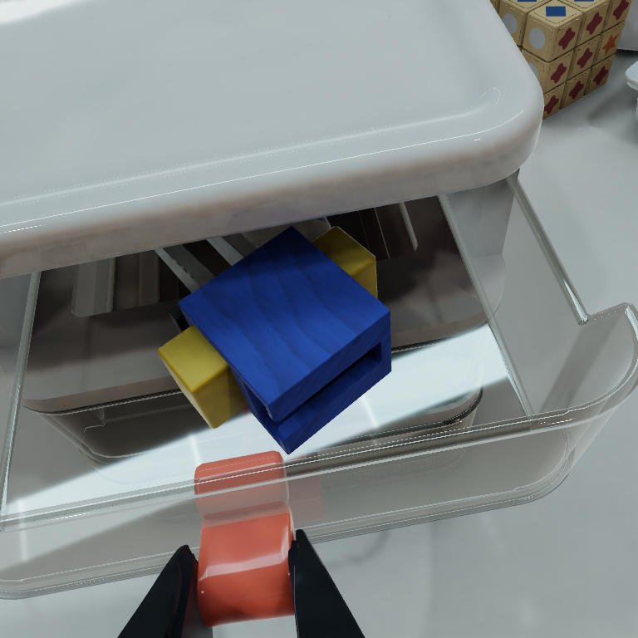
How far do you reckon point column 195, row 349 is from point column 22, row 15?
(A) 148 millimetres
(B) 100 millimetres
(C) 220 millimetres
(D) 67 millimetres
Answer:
(B) 100 millimetres
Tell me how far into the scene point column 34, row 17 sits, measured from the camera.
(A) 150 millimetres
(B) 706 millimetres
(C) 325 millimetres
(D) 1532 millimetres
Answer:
(A) 150 millimetres
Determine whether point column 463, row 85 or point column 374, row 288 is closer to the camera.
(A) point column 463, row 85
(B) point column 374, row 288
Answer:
(A) point column 463, row 85
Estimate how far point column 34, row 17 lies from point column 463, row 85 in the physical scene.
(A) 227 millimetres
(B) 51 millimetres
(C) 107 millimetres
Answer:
(C) 107 millimetres
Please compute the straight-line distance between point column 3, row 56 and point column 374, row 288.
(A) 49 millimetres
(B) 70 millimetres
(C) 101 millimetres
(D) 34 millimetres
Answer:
(C) 101 millimetres
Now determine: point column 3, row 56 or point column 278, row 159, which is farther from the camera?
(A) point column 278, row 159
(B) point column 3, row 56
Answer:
(B) point column 3, row 56
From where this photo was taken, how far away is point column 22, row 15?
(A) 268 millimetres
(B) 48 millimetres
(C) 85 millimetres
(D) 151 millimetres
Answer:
(D) 151 millimetres
